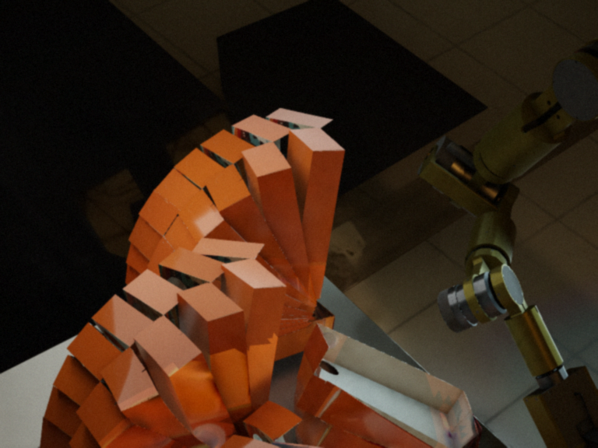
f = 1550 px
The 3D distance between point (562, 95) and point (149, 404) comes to 0.7 meters.
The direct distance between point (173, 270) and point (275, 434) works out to 0.3 meters.
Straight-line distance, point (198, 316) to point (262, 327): 0.1 meters.
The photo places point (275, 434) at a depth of 1.9 meters.
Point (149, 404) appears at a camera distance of 1.9 meters.
